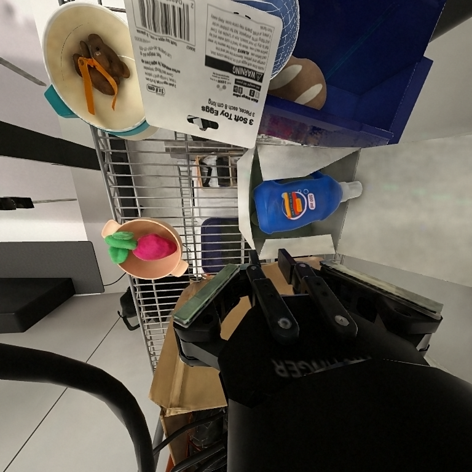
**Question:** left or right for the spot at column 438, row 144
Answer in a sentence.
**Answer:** Pretty sure it's right.

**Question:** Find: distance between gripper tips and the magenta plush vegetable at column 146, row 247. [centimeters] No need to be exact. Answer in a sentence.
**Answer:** The magenta plush vegetable at column 146, row 247 is 22cm away.

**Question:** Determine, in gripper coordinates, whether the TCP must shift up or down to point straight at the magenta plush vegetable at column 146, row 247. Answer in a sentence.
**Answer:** In the gripper's frame, pointing straight at the magenta plush vegetable at column 146, row 247 requires the gripper to move down.

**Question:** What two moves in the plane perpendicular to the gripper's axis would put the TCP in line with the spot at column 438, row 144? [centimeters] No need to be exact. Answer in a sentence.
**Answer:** To center the spot at column 438, row 144 on the tool axis, the gripper moves 16cm to the right and 11cm up.

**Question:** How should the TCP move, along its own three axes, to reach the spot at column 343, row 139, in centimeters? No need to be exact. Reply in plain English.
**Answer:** 13cm to the right, 15cm up and 11cm forward, relative to the hand.

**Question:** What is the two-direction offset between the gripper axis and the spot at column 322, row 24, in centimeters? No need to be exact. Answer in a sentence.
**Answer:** To line the gripper up with the spot at column 322, row 24 in its own frame, it should move 7cm to the right and 27cm up.

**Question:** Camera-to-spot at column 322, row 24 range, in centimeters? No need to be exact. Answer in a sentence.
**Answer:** I'd say 18cm.

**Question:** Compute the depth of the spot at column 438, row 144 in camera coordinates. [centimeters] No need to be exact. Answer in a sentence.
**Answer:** It's roughly 14cm from the lens.

